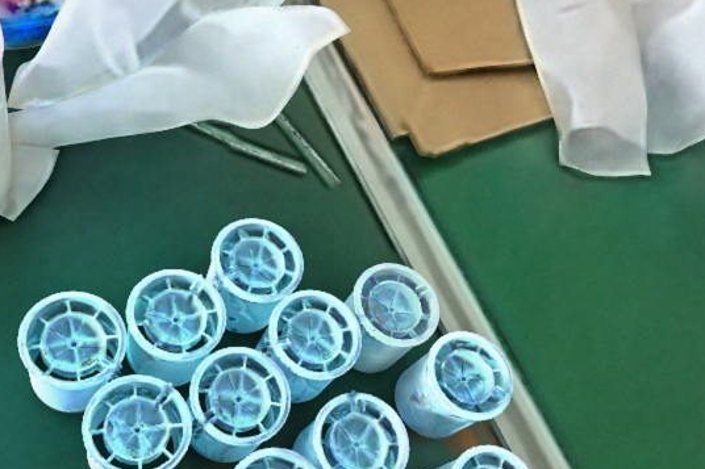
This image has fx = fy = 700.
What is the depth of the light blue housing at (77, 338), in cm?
39.3
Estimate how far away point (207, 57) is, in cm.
46.7
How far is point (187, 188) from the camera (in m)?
0.481
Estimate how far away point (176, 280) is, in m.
0.399
